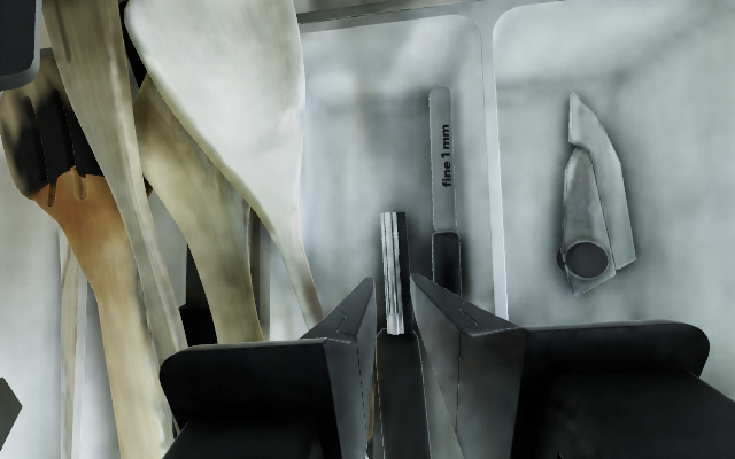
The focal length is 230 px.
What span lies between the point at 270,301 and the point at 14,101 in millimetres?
147

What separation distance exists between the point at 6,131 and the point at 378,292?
7.44 inches

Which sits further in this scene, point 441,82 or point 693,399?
point 441,82

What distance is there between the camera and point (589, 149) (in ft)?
0.402

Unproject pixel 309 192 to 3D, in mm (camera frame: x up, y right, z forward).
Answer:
(22, -34, 136)

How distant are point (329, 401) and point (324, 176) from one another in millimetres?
123

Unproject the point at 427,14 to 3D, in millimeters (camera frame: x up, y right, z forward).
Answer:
(91, 25, 98)

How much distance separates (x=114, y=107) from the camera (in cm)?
9.2

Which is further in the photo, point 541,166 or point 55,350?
point 55,350

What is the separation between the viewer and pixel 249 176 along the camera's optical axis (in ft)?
0.276

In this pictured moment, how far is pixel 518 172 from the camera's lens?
13.2 cm

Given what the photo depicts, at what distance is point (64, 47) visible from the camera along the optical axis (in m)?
0.098

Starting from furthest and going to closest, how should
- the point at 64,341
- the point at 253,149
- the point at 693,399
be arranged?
the point at 64,341
the point at 253,149
the point at 693,399

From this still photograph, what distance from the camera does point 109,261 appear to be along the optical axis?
10.5 centimetres

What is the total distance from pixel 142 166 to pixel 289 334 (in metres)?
0.098

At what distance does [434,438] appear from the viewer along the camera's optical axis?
13.0 centimetres

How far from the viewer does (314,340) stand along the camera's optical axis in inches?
1.50
